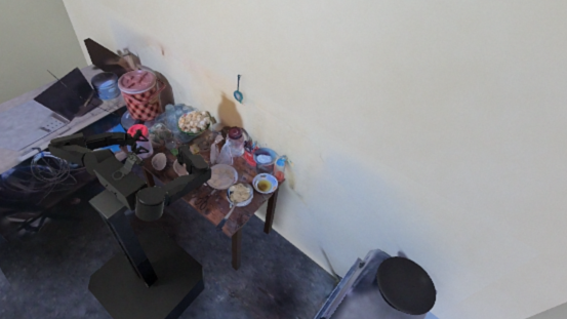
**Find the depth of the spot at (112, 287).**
Roughly 7ft

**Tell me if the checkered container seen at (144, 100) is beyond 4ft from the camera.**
Yes

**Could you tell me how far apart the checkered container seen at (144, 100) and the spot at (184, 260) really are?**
Roughly 4ft

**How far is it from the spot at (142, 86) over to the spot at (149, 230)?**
Roughly 4ft

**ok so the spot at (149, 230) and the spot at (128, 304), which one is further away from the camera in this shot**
The spot at (149, 230)

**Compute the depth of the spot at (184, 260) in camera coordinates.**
Roughly 7ft

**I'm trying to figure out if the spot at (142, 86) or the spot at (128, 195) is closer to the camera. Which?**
The spot at (128, 195)

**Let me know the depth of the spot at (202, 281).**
Roughly 7ft

